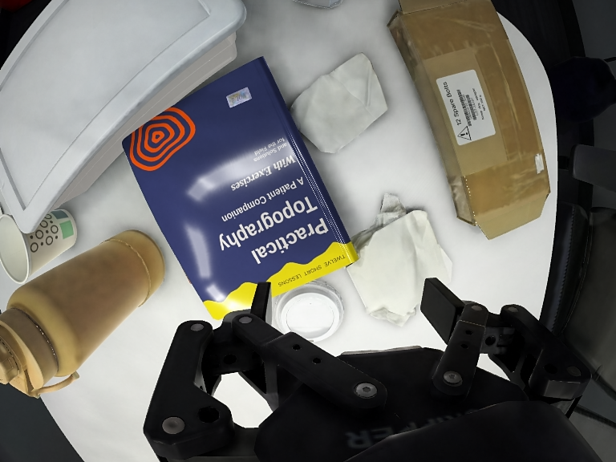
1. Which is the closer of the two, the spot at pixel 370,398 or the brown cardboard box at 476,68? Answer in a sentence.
The spot at pixel 370,398 sits closer.
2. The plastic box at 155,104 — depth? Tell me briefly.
Roughly 25.7 cm from the viewpoint.
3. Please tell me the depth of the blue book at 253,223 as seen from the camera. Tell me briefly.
Somewhere near 30.7 cm.
